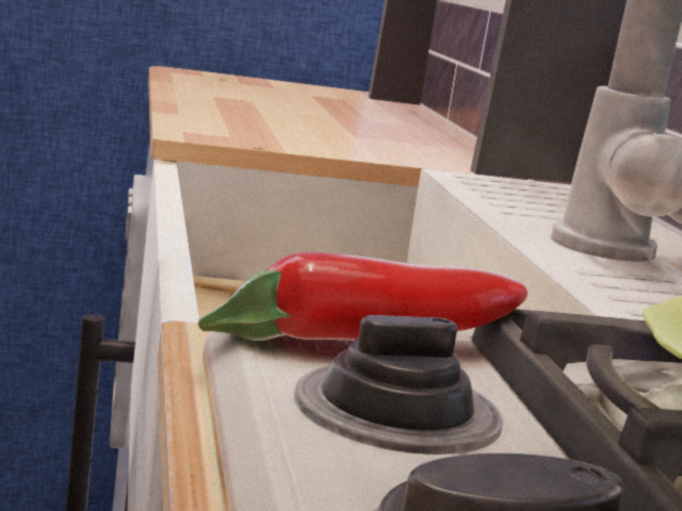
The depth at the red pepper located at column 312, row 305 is 286mm.
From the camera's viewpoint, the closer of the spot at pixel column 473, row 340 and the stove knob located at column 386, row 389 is the stove knob located at column 386, row 389.
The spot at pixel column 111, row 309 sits 1107mm from the camera.
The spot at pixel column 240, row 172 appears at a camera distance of 659mm.
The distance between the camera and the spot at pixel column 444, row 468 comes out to 183mm.
